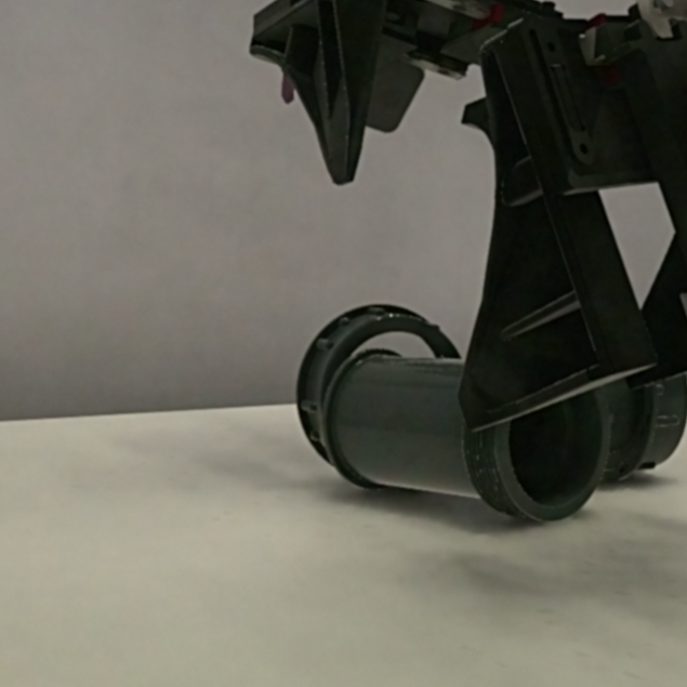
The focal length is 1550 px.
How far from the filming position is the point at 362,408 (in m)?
0.568

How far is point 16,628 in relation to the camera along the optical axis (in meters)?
0.401

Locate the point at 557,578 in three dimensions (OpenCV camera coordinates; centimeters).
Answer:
(6.1, 6.7, 44.9)

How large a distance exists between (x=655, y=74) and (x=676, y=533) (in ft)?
0.519

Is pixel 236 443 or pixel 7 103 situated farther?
pixel 7 103

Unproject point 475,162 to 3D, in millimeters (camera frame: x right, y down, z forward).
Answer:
(82, -113, 965)

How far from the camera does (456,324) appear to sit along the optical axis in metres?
0.969

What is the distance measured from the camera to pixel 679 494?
578 millimetres

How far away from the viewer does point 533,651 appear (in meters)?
0.374

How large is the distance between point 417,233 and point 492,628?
57.6 cm

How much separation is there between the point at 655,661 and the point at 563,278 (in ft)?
0.413

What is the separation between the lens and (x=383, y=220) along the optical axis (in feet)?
3.105

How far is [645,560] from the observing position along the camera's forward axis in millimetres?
470

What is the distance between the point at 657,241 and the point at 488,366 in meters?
0.566

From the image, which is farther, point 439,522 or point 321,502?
point 321,502

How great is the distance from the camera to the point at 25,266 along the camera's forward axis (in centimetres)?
87.2

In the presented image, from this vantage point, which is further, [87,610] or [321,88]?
[321,88]
